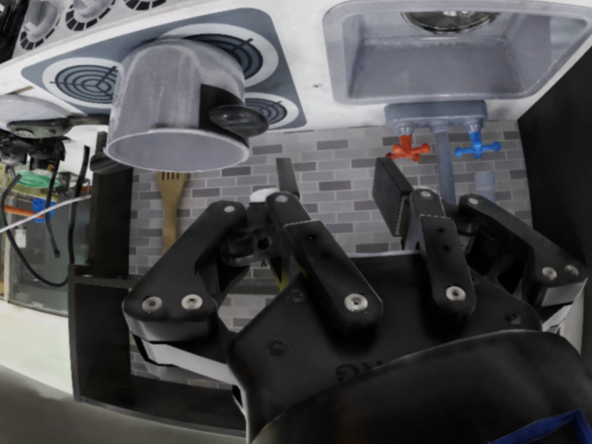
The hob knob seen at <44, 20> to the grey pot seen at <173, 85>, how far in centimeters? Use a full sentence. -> distance from the hob knob seen at <44, 20> to the grey pot seen at <173, 85> is roughly 17.7 centimeters
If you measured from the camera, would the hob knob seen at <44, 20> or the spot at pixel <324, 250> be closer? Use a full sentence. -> Looking at the hob knob seen at <44, 20> and the spot at pixel <324, 250>, the camera sits closer to the spot at pixel <324, 250>.
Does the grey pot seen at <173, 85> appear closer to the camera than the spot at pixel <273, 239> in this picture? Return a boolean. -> False
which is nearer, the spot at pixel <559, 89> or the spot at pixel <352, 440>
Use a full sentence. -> Comparing the spot at pixel <559, 89> with the spot at pixel <352, 440>, the nearer to the camera is the spot at pixel <352, 440>.
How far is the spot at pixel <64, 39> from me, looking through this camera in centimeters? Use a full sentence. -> Measured from the camera, the spot at pixel <64, 39> is 23.3 centimeters away.
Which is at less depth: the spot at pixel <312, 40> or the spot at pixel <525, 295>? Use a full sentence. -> When the spot at pixel <312, 40> and the spot at pixel <525, 295> are compared by distance to the camera, the closer is the spot at pixel <525, 295>.
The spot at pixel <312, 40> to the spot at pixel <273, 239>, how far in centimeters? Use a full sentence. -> A straight line from the spot at pixel <312, 40> to the spot at pixel <273, 239> would be 20.9 centimeters long.
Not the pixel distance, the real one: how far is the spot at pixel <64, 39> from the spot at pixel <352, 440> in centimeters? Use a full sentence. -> Measured point to point, the spot at pixel <64, 39> and the spot at pixel <352, 440> are 33.2 centimeters apart.
